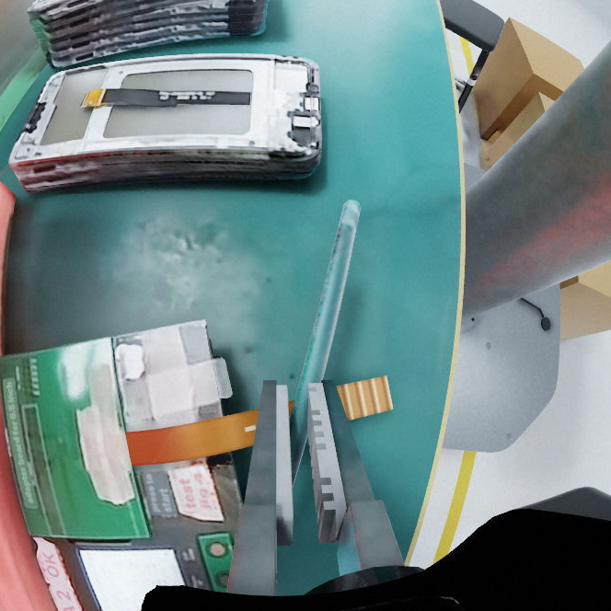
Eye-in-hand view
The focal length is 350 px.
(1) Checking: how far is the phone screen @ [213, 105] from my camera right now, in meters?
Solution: 0.149 m
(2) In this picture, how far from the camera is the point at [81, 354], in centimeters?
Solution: 10.9 cm
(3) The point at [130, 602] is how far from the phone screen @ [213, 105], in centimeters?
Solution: 22.5 cm
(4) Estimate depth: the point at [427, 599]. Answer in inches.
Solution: 0.5 in
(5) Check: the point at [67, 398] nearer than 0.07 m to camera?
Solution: no
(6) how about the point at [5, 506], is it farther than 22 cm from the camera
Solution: no
